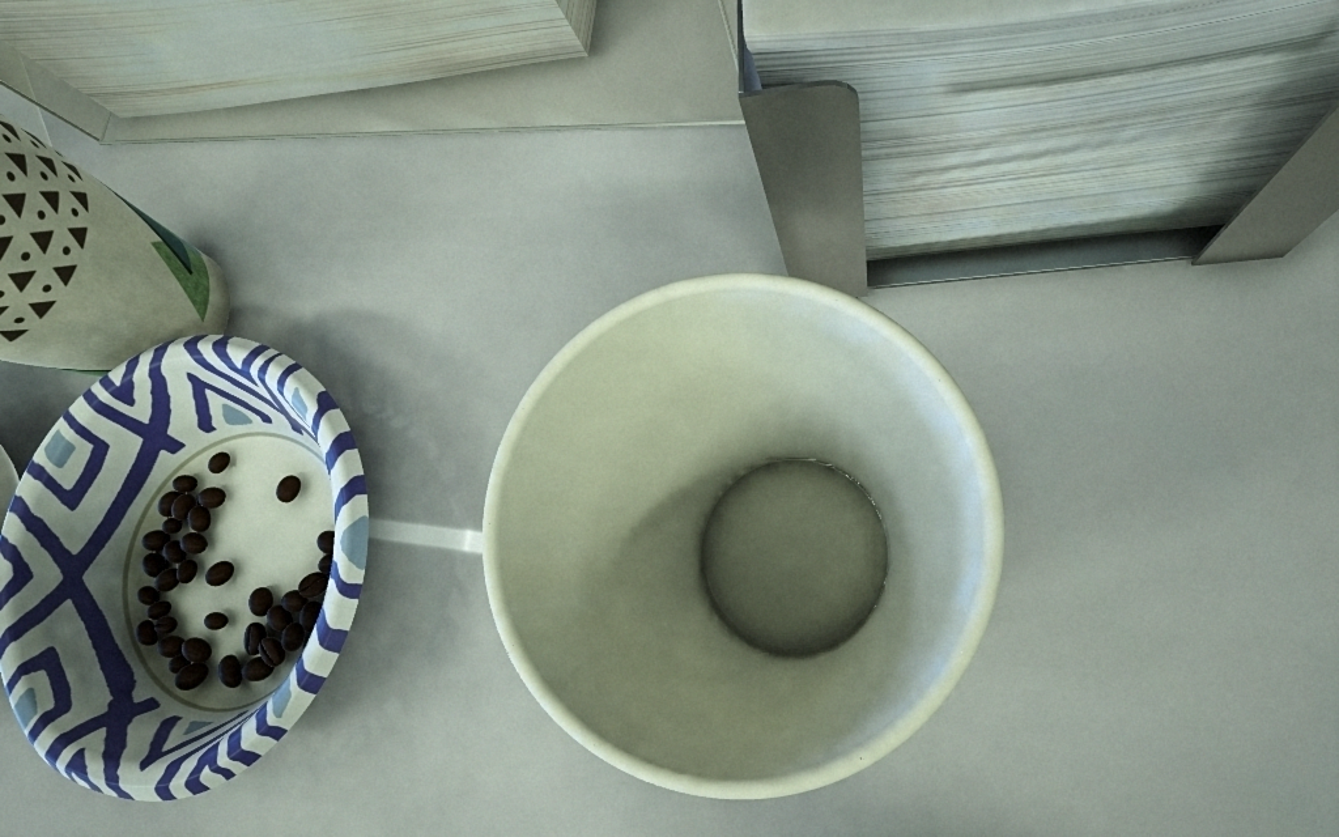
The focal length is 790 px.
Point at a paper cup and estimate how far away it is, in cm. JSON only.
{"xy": [793, 608], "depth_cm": 22.8}
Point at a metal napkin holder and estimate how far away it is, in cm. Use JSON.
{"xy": [811, 149], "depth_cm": 17.1}
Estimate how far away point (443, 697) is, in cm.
25.8
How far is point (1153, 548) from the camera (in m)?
0.21
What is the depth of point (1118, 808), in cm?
20.4
